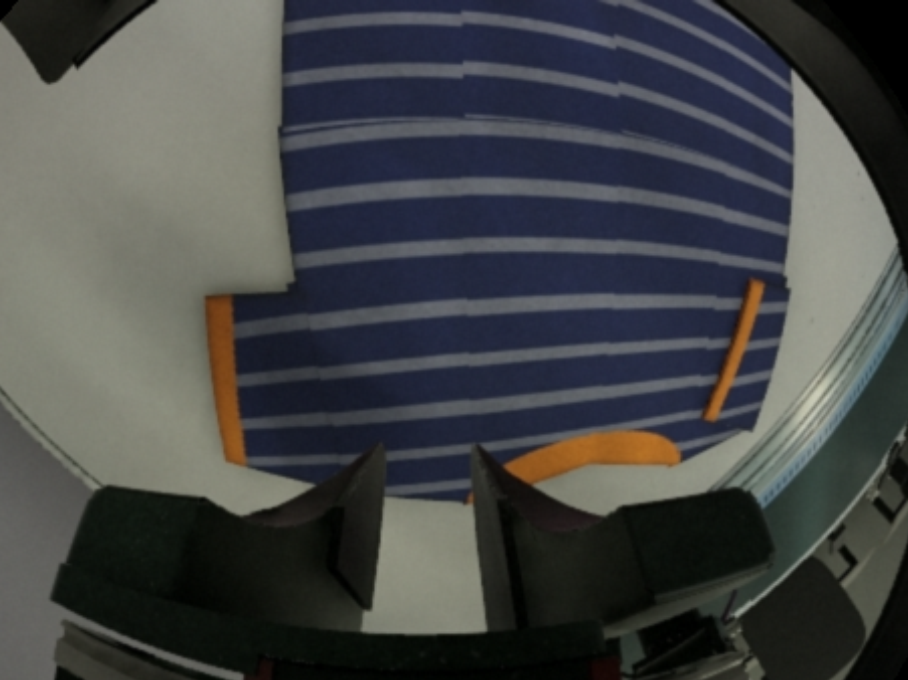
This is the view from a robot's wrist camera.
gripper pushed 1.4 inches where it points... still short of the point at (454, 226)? yes
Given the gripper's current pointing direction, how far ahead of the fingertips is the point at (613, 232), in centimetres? 8.0 centimetres.
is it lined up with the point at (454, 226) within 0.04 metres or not no
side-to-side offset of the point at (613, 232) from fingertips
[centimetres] About 8.8 centimetres to the right.
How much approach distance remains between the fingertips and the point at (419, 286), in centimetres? That'd be 6.2 centimetres.
